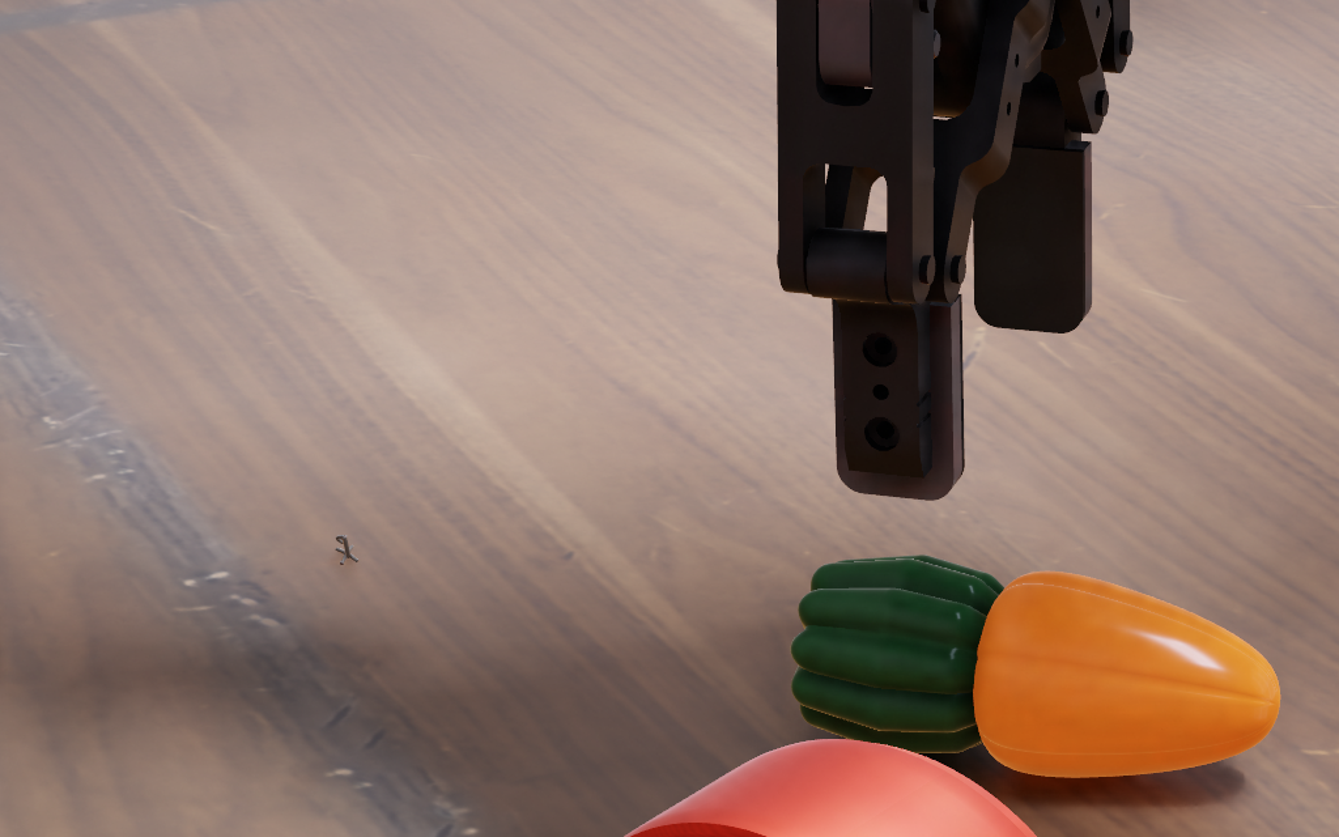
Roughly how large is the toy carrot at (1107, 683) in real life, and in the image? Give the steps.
True size ≈ 9.2 cm
Edges: (804, 628), (1277, 715)
Size in pixels = √((1277 − 804)² + (715 − 628)²) = 481 px
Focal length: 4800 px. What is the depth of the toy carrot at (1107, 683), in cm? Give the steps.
Distance from the camera = focal length × true size / size in pixels = 4800 × 9.2 / 481 = 91.8 cm
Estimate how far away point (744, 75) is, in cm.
134.0
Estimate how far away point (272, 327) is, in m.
1.167
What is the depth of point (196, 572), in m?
1.030
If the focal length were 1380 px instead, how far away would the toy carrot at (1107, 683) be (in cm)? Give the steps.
Distance from the camera = focal length × true size / size in pixels = 1380 × 9.2 / 481 = 26.4 cm
